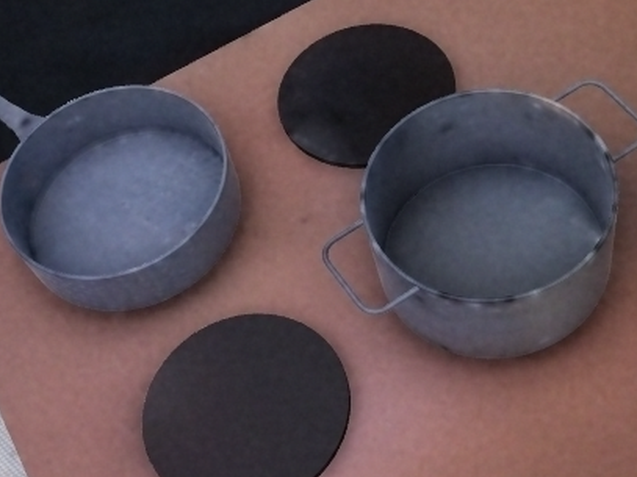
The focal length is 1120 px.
Can you see whether the surface at (57, 63) or the surface at (634, 255) is farther from the camera? Answer: The surface at (57, 63).
Report the point-to-point distance between the surface at (453, 14) and the surface at (634, 255). (Unit: centimetres) No need to be exact. Spell it out. Answer: Nineteen centimetres.
Can you estimate how far the gray pan at pixel (80, 211) is from the gray pot at pixel (442, 219) (centimetres)? No need to be exact. Spell it out. Answer: Nineteen centimetres.
I'd like the distance from the camera to the gray pot at pixel (442, 219). (Unit: centimetres) No need to be exact. Spell it out. Answer: Fifty-six centimetres.
Give me the range from the camera to the gray pan at pixel (80, 211). (Unit: centimetres) No need to be exact. Spell it out. Answer: Sixty-one centimetres.
Where along the depth axis is the surface at (453, 14), counting from the camera (centimetres)? No need to be exact. Spell it out. Answer: Sixty-five centimetres.
I'd like the distance from the camera to the surface at (623, 268). (Unit: centimetres) No need to be exact. Spell it out. Answer: Fifty-four centimetres.
Find the distance between the surface at (609, 316) and the camera. (Unit: centimetres) No need to be exact. Spell it out. Answer: Fifty-three centimetres.
